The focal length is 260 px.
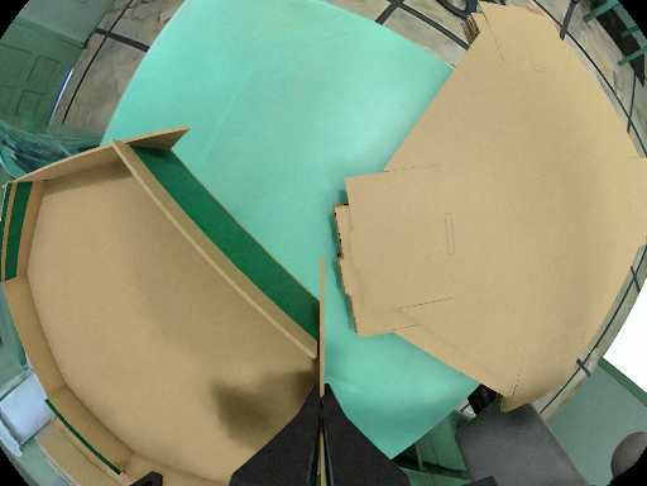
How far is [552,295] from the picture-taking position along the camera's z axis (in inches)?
8.36

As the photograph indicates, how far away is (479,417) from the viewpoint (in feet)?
1.25

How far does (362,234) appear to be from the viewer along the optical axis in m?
0.22

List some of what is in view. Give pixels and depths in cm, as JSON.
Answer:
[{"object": "brown cardboard blank", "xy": [521, 246], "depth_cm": 20.7}]

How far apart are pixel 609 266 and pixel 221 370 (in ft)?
1.48

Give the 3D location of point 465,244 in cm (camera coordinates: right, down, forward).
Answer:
(12.7, 0.2, 21.2)

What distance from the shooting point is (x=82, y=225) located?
0.13 m

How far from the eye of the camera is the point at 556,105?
0.574ft

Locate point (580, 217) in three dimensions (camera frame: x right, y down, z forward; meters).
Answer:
(0.289, -0.029, 0.194)

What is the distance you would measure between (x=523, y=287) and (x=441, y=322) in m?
0.10

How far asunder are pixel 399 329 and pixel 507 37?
32.7 centimetres

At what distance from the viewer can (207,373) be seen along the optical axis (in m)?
0.15

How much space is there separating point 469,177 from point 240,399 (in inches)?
9.81

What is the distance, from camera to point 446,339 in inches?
9.02

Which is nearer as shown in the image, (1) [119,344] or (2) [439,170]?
(1) [119,344]

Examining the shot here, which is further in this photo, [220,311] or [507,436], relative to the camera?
[507,436]

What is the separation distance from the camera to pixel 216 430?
15.9 centimetres

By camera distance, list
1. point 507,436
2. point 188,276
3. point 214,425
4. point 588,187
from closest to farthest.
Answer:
point 188,276, point 214,425, point 588,187, point 507,436
